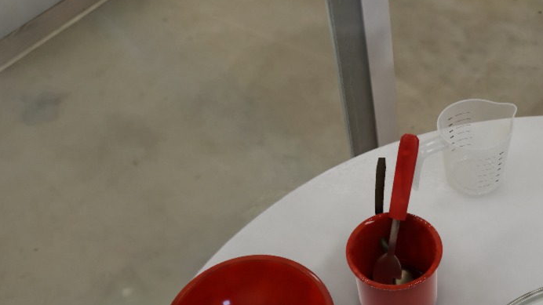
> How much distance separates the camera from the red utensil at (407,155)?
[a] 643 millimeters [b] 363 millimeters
a
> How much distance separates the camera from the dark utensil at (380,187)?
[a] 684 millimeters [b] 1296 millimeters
a
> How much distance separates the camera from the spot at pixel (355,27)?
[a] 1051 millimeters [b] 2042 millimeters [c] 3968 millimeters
a
